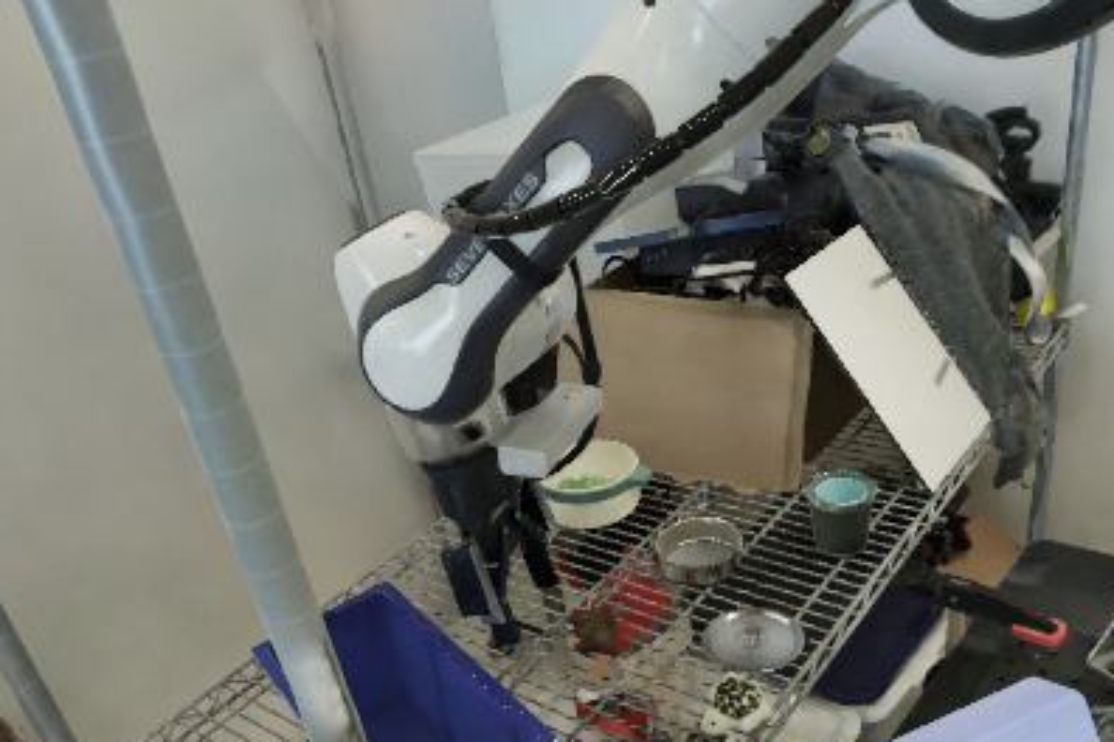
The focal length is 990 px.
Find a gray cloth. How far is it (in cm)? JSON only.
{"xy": [893, 215], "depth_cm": 124.9}
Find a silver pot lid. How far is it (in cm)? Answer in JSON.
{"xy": [727, 639], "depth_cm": 97.7}
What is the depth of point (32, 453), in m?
1.464
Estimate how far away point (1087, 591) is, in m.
0.905
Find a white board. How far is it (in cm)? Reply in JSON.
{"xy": [845, 288], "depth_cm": 117.5}
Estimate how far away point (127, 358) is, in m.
1.538
